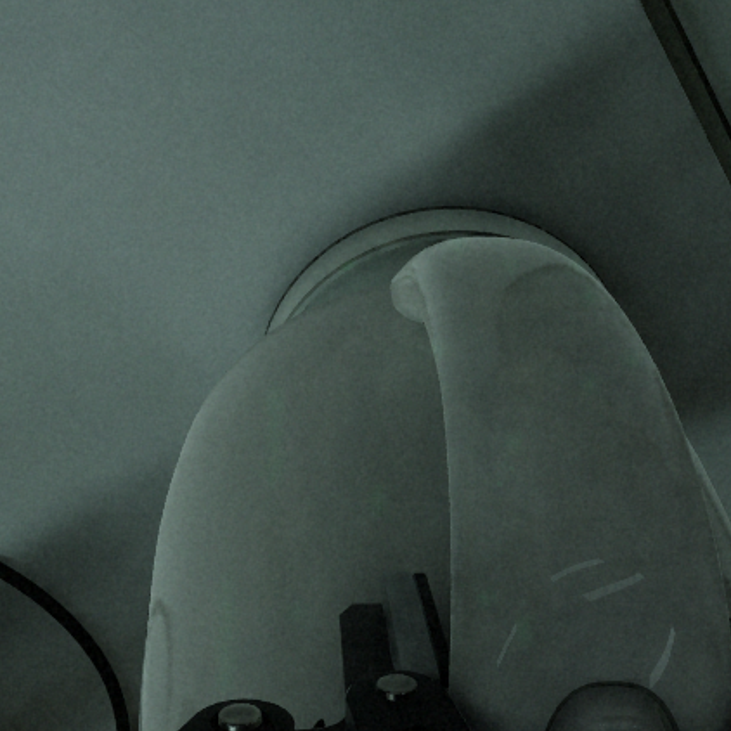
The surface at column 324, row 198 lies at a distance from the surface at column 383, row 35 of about 0.068 m.
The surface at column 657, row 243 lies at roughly 0.451 m from the camera.
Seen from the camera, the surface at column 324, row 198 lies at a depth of 0.437 m.
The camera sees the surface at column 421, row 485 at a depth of 0.211 m.
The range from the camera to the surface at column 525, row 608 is 0.122 m.
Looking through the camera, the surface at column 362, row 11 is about 0.407 m away.
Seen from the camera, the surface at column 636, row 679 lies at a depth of 0.119 m.
